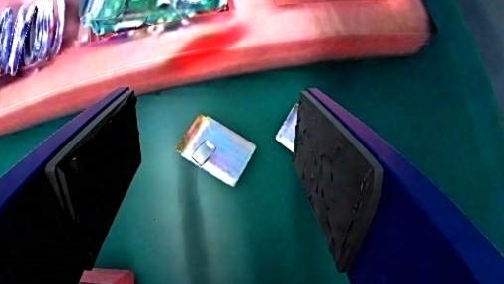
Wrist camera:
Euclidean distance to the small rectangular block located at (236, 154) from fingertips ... 7.5 centimetres
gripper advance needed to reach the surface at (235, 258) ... 3.0 centimetres
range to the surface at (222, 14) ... 14.8 centimetres
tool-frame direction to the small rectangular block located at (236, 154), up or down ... down
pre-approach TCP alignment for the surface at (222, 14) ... 0.2 centimetres to the right, then 3.7 centimetres up
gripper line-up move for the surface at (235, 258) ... 1.0 centimetres to the right, then 9.2 centimetres down
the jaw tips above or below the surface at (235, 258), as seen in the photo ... above
